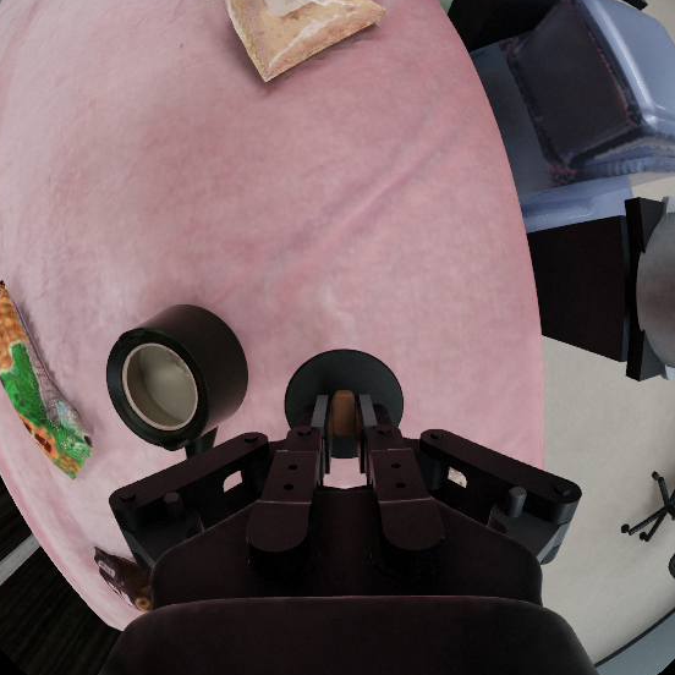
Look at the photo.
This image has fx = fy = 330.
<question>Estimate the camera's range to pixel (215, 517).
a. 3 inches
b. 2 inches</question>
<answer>a</answer>
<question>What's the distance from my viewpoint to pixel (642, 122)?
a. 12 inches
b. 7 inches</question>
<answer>b</answer>
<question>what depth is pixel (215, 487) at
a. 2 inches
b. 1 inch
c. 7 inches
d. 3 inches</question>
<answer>d</answer>
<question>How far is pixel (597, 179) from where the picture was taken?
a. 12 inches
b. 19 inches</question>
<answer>a</answer>
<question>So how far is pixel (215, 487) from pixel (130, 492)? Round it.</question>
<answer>1 inch</answer>
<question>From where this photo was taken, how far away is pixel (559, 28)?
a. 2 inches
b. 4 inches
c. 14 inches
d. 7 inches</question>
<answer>d</answer>
